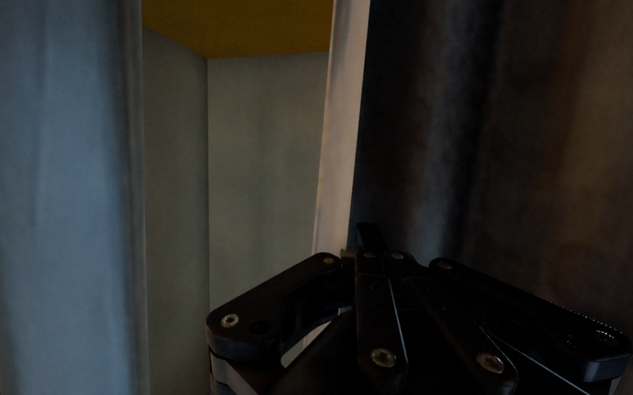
### What's the camera's distance to pixel (212, 130) in m? Tell me briefly.
Looks like 1.085 meters.

### If I'm looking through this camera, how far away is pixel (465, 144) in m? Tell me briefly.
Its depth is about 0.172 meters.

### What's the spatial distance between pixel (575, 75) and pixel (310, 81) in m? Tell me briefly.
Somewhere around 0.916 meters.

### Say which is nearer to the lens: pixel (310, 81) or pixel (575, 75). Tell me briefly.
Pixel (575, 75), by the look of it.

### Which one is farther, camera-wise: pixel (199, 154) or pixel (226, 389)? Tell me briefly.
Pixel (199, 154) is the more distant one.

### How far is pixel (212, 130) from pixel (226, 389) in m? Tell me briefly.
About 1.121 meters apart.

